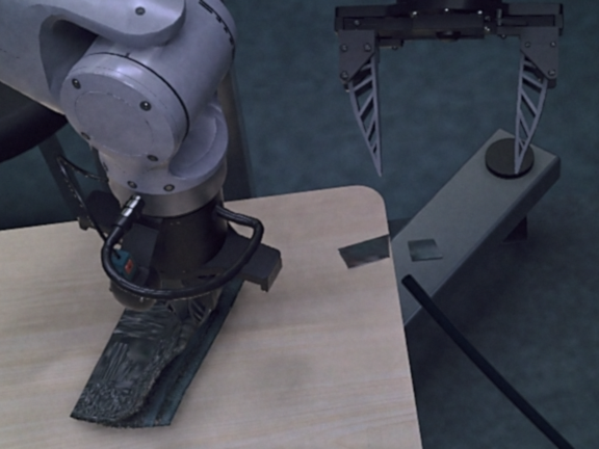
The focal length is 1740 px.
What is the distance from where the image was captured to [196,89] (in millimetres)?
1014

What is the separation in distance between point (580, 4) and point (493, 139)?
0.422 metres

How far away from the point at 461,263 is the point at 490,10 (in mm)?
862

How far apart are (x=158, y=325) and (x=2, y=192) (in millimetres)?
1001

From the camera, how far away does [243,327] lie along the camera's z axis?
1.288 metres

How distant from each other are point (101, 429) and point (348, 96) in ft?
3.659

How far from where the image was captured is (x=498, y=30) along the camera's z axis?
1.073 m

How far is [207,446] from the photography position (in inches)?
48.16

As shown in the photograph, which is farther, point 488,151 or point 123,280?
point 488,151

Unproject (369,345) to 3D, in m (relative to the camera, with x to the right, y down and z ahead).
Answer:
(0.051, 0.088, 1.267)

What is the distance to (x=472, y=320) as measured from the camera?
203.4 centimetres

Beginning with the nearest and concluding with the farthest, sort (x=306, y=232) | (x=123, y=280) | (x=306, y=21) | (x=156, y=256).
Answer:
(x=123, y=280)
(x=156, y=256)
(x=306, y=232)
(x=306, y=21)

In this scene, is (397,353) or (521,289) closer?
(397,353)

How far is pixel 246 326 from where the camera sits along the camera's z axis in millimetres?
1288

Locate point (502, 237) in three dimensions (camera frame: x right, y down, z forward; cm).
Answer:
(22.9, 1.5, 196.6)

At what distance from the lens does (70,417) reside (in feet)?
4.102

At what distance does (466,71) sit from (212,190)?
49.20 inches

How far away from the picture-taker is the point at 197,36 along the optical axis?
1018 millimetres

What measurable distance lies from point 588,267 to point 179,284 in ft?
3.138

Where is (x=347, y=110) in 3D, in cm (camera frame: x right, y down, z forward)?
(6.3, -14.8, 227.3)

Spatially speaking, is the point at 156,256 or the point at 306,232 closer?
the point at 156,256

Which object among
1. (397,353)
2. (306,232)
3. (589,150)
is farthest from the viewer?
(589,150)

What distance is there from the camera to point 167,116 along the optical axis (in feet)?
3.264
